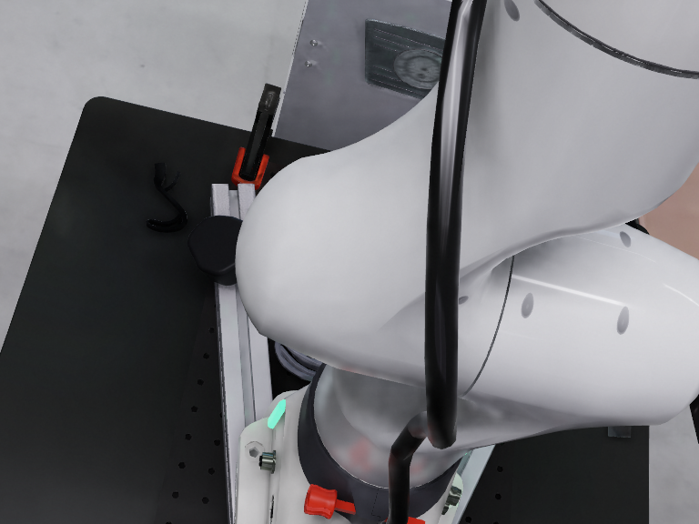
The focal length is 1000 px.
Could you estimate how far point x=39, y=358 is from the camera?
86.5cm
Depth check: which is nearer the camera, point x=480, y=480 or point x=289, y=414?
point x=289, y=414
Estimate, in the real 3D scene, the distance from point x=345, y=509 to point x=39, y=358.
34.1cm
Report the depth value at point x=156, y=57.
187.3cm
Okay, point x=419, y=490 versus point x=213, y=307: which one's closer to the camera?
point x=419, y=490
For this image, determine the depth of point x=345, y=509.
66.8cm
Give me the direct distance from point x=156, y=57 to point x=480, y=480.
124.3cm
